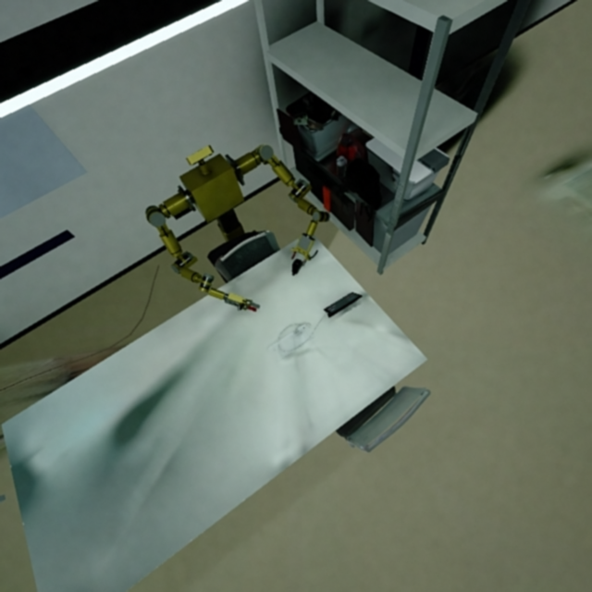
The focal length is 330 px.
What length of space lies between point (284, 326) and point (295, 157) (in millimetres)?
2090

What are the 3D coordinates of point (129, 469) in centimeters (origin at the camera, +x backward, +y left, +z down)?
(-183.7, 92.8, 96.9)

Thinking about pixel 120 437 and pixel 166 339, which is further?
pixel 166 339

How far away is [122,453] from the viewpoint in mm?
1878

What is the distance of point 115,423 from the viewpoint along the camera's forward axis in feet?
6.42

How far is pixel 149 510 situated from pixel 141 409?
0.53 m

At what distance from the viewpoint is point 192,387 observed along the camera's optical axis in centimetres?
200.7

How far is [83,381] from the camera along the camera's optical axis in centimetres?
209.4

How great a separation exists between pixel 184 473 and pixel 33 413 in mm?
1066

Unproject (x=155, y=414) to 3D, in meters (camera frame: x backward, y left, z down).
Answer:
(-1.956, 0.833, 0.707)

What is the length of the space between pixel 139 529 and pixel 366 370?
1.47 metres

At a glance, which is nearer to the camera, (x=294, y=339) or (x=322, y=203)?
(x=294, y=339)

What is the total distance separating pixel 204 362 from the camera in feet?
6.79

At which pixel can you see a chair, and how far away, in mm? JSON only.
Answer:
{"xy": [228, 261], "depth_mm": 2265}

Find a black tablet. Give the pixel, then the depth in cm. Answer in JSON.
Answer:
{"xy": [335, 309], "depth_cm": 203.5}

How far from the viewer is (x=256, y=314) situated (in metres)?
2.18

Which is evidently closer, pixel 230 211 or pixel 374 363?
pixel 374 363

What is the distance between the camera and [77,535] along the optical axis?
5.653 feet

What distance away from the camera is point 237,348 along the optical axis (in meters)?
2.09
